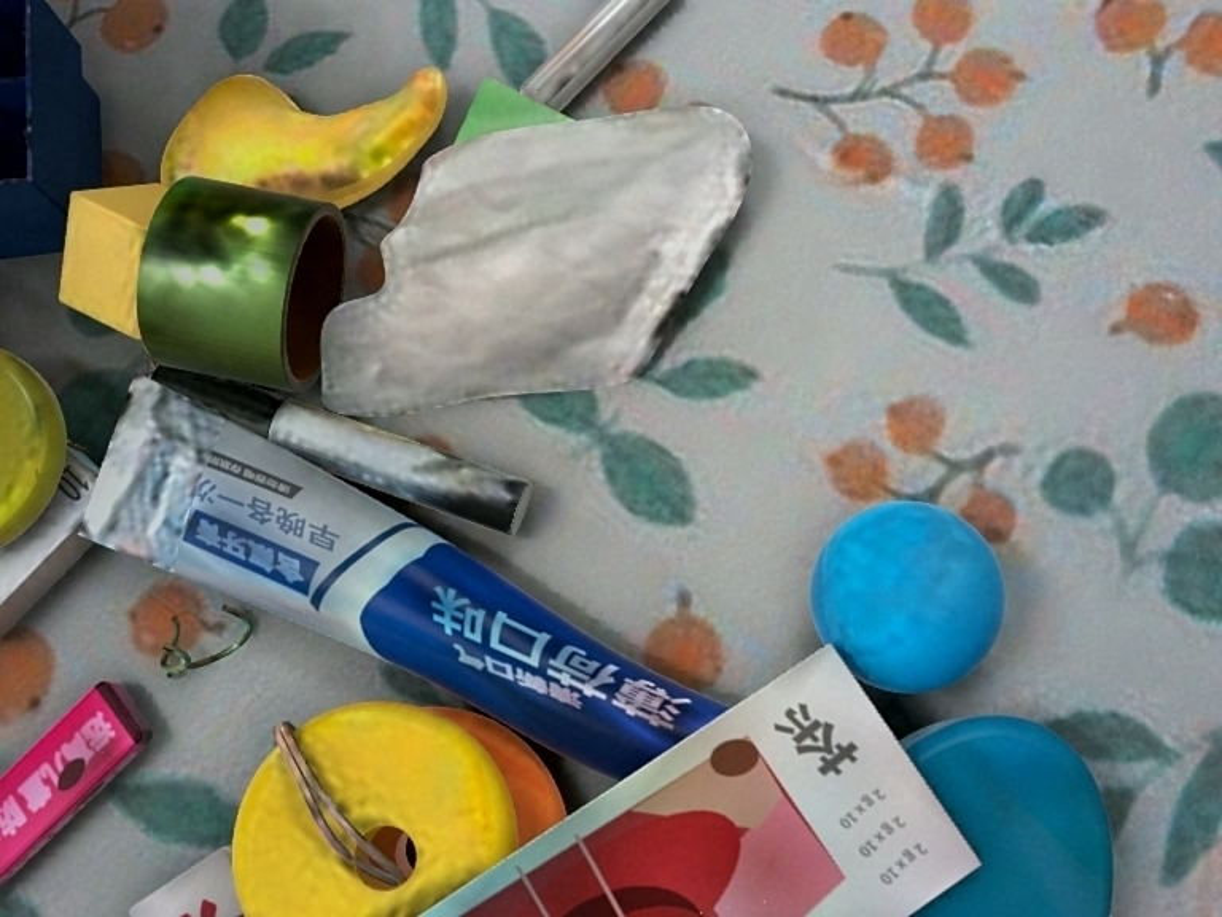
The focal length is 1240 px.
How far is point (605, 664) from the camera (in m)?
0.341
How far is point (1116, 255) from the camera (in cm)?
39.3
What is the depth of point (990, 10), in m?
0.414
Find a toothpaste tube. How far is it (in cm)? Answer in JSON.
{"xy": [439, 608], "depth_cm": 34.2}
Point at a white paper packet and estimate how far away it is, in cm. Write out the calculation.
Position in the image: (495, 271)
Endpoints: (517, 129), (552, 391)
Apparent size = sqrt((552 - 517)^2 + (391 - 129)^2) = 264 px
Physical size: about 8.0 cm
Depth = focal length * physical size / apparent size = 1240 * 8.0 / 264 = 37.6 cm
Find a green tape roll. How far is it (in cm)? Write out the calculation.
Position in the image: (253, 284)
Endpoints: (222, 377), (260, 187)
Apparent size = sqrt((260 - 222)^2 + (377 - 187)^2) = 194 px
Physical size: about 5.5 cm
Depth = focal length * physical size / apparent size = 1240 * 5.5 / 194 = 35.2 cm
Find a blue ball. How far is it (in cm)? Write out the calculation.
Position in the image: (877, 591)
Endpoints: (838, 527), (978, 666)
Apparent size = sqrt((978 - 838)^2 + (666 - 527)^2) = 197 px
Physical size: about 5.2 cm
Depth = focal length * physical size / apparent size = 1240 * 5.2 / 197 = 32.7 cm
